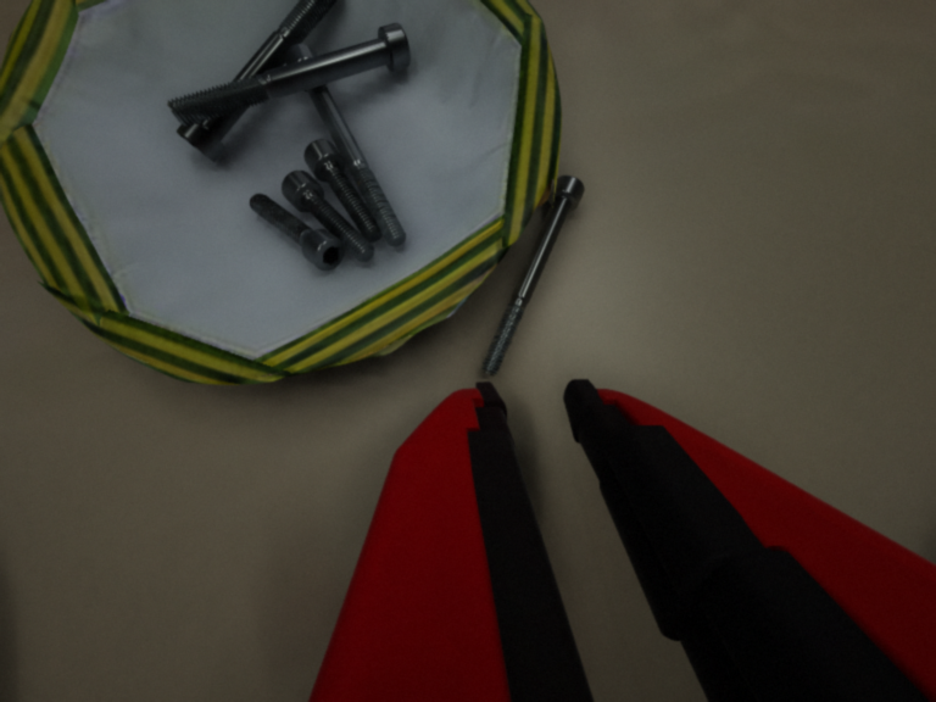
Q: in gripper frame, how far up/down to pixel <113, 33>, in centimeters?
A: up by 8.3 cm
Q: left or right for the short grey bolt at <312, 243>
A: left
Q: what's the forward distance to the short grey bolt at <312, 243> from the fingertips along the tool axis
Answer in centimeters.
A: 2.6 cm
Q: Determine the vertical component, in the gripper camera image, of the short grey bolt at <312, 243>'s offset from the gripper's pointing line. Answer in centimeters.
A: up by 3.0 cm
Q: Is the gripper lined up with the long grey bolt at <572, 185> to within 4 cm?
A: no
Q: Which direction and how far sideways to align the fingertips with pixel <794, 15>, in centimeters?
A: right by 11.3 cm
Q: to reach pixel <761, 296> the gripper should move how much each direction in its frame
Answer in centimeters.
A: right by 9.0 cm, then up by 1.2 cm, then forward by 3.9 cm
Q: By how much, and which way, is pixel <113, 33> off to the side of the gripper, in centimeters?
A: left by 10.7 cm
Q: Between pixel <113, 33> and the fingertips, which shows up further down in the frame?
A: the fingertips
